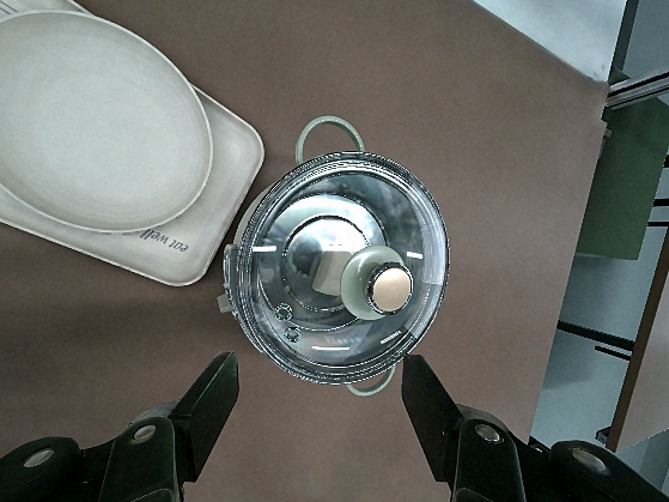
**Question:** The clear glass pot lid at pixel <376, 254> — how far ahead of the fingertips along the approach axis (cm)? No need to be exact.
**Answer:** 12 centimetres

**Question:** Give me the in-plane correction for aiming the gripper at the white plate at pixel <144, 144>. Measure in cm. No need to be exact.
**Answer:** Left 20 centimetres; up 15 centimetres

**Question:** What planar move lines the claw up with the clear glass pot lid, no forward motion (cm)? No need to be exact.
**Answer:** Right 4 centimetres; up 4 centimetres

**Question:** What's the left-right and up-down distance between where the gripper is pointing and the pale green pot at pixel <233, 267> (cm)? No need to be exact.
**Answer:** Left 9 centimetres; up 2 centimetres

**Question:** Lateral offset, tool tip to the spot at <200, 369> (cm)? No need to be exact.
**Answer:** Left 18 centimetres

**Question:** How much reach is still needed along the approach axis to get level with the white plate at pixel <144, 144> (cm)? No need to be exact.
**Answer:** 20 centimetres

**Question:** I'd like the distance from the camera to the pale green pot at pixel <233, 267>. Measure in cm. No need to be exact.
**Answer:** 23 centimetres

